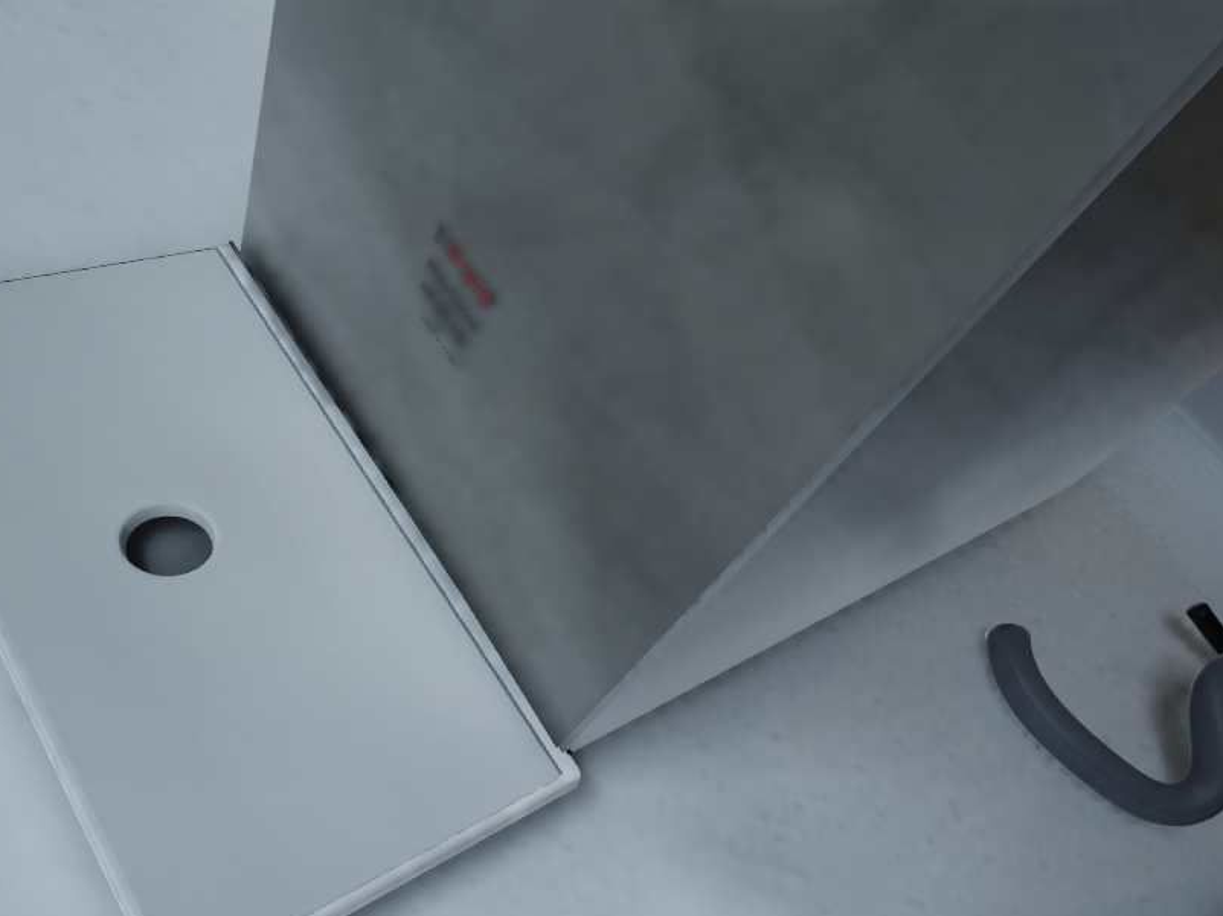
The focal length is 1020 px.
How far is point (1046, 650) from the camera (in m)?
0.335
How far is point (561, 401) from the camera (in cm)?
19.4
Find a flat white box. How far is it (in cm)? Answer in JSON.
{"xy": [118, 576], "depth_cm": 22.4}
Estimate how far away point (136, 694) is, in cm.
21.2
